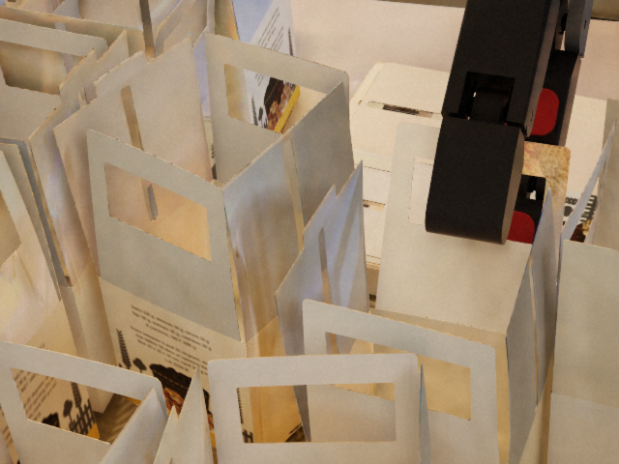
**Looking from the camera, how much further away is pixel (x=207, y=99) than pixel (x=479, y=322) in metres? A rough figure will do.**
0.17 meters

**Could you estimate how far pixel (x=580, y=142) is from the camera in metres? A rough figure will do.**
1.02 meters

**Order pixel (x=114, y=158) and the white box located at (x=406, y=421) by distance to the camera: which is closest?**
The white box located at (x=406, y=421)

**Pixel (x=374, y=126) is further than pixel (x=463, y=322) by how much in metres? A rough figure will do.**
0.25 meters

**How far off is pixel (x=476, y=398) from whoever took this picture in metres? A rough figure will do.**
0.67 meters

